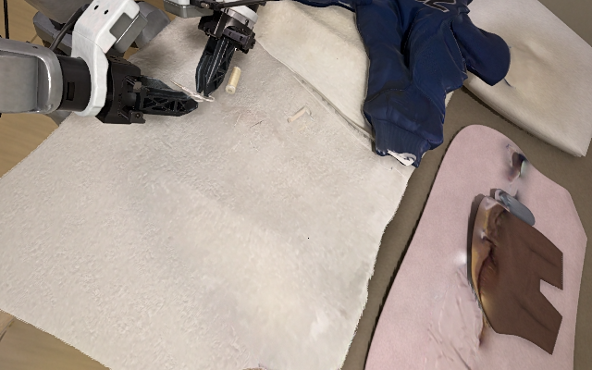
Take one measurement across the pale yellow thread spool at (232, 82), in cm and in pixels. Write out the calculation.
True size: about 5.3 cm
Opposite edges: (229, 93), (237, 67)
Size in pixels = sqrt((237 - 229)^2 + (93 - 67)^2) = 27 px
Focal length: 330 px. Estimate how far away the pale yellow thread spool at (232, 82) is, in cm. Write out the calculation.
Depth = focal length * true size / size in pixels = 330 * 5.3 / 27 = 64.8 cm
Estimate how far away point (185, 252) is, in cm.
44.8
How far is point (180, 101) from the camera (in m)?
0.360
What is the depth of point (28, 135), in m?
1.170
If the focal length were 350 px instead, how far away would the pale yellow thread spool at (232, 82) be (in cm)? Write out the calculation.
Depth = focal length * true size / size in pixels = 350 * 5.3 / 27 = 68.7 cm
